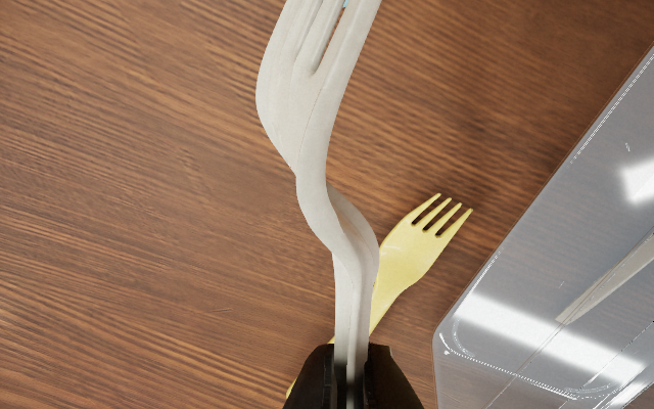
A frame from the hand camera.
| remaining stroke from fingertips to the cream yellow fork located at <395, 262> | 116 millimeters |
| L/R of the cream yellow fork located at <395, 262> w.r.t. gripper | right |
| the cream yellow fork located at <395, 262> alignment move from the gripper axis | right: 24 millimeters, down: 51 millimeters |
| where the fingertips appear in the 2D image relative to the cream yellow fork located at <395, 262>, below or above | below |
